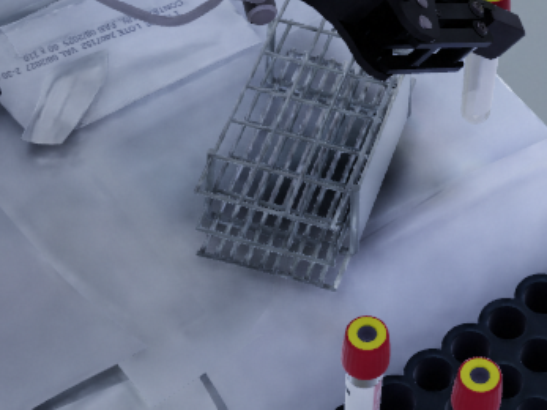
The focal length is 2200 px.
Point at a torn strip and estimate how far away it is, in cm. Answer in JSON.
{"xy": [66, 87], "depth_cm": 89.7}
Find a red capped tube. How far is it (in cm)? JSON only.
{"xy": [484, 374], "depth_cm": 73.3}
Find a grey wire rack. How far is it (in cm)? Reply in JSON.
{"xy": [358, 194], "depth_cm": 83.3}
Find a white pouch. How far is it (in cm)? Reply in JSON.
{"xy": [219, 30], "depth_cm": 93.0}
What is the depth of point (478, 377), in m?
0.733
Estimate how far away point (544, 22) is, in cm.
200.0
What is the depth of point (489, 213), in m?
0.877
